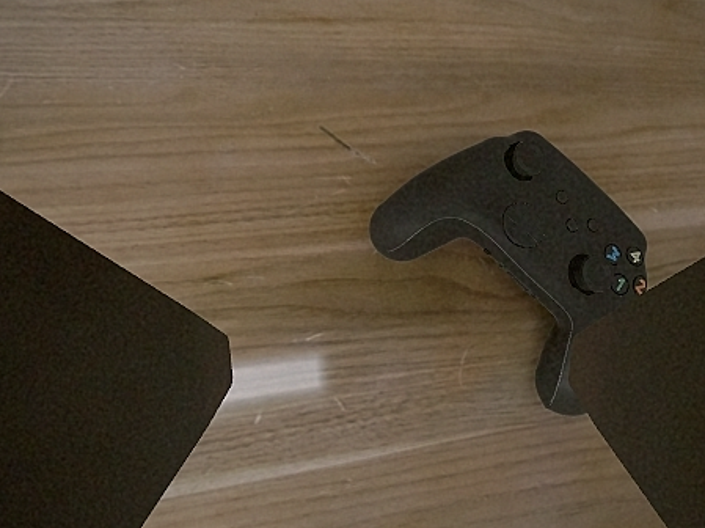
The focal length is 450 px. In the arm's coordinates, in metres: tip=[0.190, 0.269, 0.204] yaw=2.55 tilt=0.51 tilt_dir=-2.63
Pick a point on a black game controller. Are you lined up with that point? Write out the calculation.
Black game controller: pixel (485, 192)
Going straight down, the gripper lands at: (329, 329)
Error right in the picture ~ 0.070 m
Error up in the picture ~ 0.068 m
Picture right, in the arm's axes = (cos(yaw), sin(yaw)) = (cos(2.55), sin(2.55)) = (-0.830, 0.558)
Picture up, in the arm's axes = (-sin(yaw), cos(yaw)) = (-0.558, -0.830)
Move = error right * picture right + error up * picture up = 0.070 * (-0.830, 0.558) + 0.068 * (-0.558, -0.830) = (-0.096, -0.017) m
New position = tip + move = (0.190, 0.269) + (-0.096, -0.017) = (0.094, 0.252) m
Distance to move = sqrt((-0.096)**2 + (-0.017)**2) = 0.097 m
Lined up (within 0.02 m)? 0.097 >= 0.02, so no
